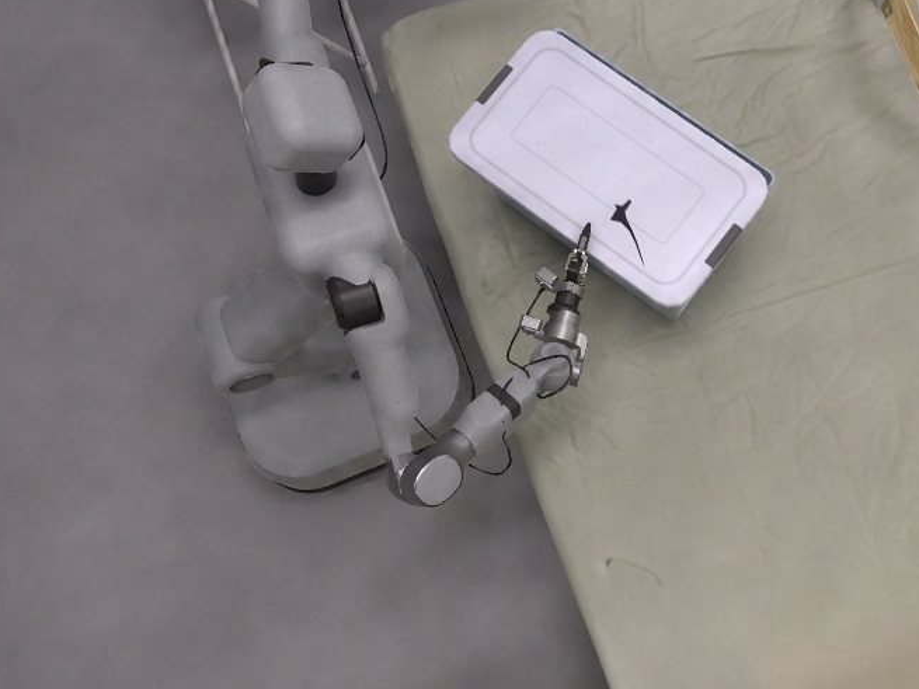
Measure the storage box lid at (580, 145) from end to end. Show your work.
Physical span: about 60.8 cm
Edges: (491, 81), (726, 251)
Apparent span = sqrt((726 - 491)^2 + (251 - 81)^2) = 290 px
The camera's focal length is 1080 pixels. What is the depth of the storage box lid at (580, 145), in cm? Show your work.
Depth = focal length * physical span / apparent span = 1080 * 60.8 / 290 = 226.4 cm
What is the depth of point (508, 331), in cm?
253.6
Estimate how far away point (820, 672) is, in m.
2.355
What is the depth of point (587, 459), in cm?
246.8
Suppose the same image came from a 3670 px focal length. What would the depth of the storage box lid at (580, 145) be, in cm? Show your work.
Depth = focal length * physical span / apparent span = 3670 * 60.8 / 290 = 769.4 cm
